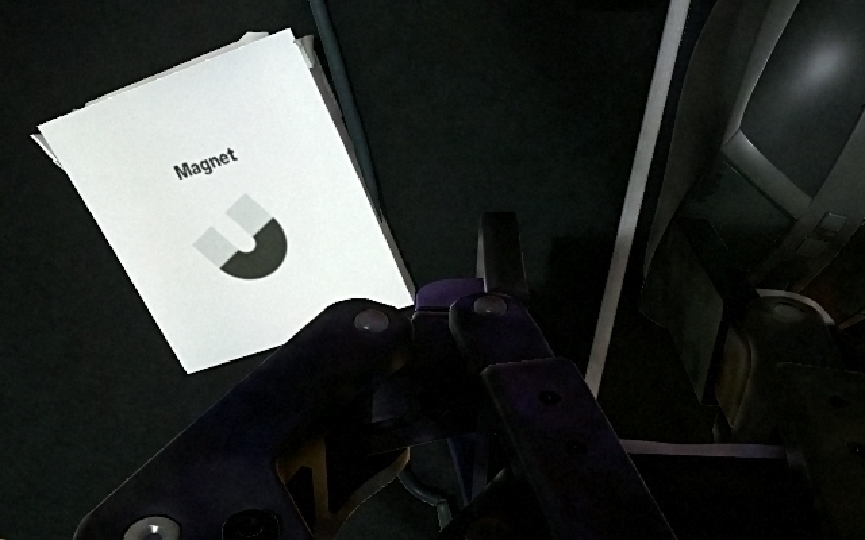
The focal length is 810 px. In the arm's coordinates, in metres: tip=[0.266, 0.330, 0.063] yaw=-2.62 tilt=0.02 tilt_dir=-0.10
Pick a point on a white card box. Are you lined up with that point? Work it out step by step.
White card box: at (257, 176)
Going straight down, the gripper lands at: (552, 140)
Gap right in the image ≈ -0.088 m
Gap up in the image ≈ -0.011 m
Image right, in the arm's axes = (cos(yaw), sin(yaw)) = (cos(-2.62), sin(-2.62)) = (-0.867, -0.498)
Image up, in the arm's axes = (-sin(yaw), cos(yaw)) = (0.498, -0.867)
Move = gap right × image right + gap up × image up = -0.088 × (-0.867, -0.498) + (-0.011) × (0.498, -0.867) = (0.071, 0.053) m
Goal = tip + move = (0.266, 0.330) + (0.071, 0.053) = (0.337, 0.383) m
Distance to move = √(0.071² + 0.053²) = 0.089 m
Lined up (within 0.02 m)? 0.089 ≥ 0.02, so no
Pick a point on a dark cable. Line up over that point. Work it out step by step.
Dark cable: at (333, 53)
Going straight down, the gripper lands at: (552, 140)
Gap right in the image ≈ -0.065 m
Gap up in the image ≈ 0.025 m
Image right, in the arm's axes = (cos(yaw), sin(yaw)) = (cos(-2.62), sin(-2.62)) = (-0.867, -0.498)
Image up, in the arm's axes = (-sin(yaw), cos(yaw)) = (0.498, -0.867)
Move = gap right × image right + gap up × image up = -0.065 × (-0.867, -0.498) + 0.025 × (0.498, -0.867) = (0.069, 0.011) m
Goal = tip + move = (0.266, 0.330) + (0.069, 0.011) = (0.335, 0.341) m
Distance to move = √(0.069² + 0.011²) = 0.070 m
Lined up already (within 0.02 m)? 0.070 ≥ 0.02, so no
